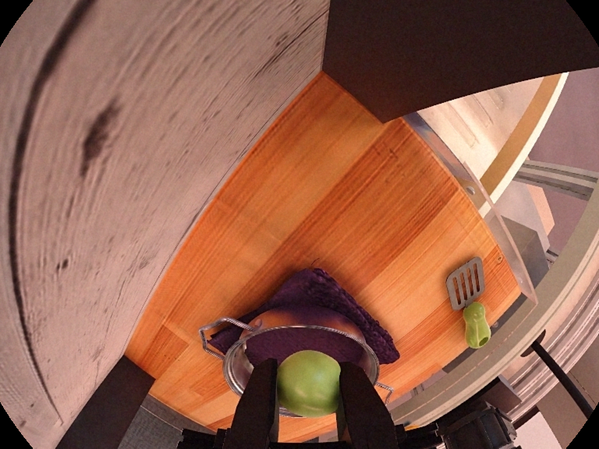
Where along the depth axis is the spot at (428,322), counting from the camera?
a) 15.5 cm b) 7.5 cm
a)

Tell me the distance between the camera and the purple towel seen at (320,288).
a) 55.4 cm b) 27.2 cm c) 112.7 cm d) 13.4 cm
d)

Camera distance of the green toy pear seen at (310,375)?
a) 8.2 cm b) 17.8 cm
a)

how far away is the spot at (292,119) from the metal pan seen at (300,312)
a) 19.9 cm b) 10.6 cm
b)

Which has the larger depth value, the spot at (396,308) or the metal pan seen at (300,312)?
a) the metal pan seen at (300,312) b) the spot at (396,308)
b)

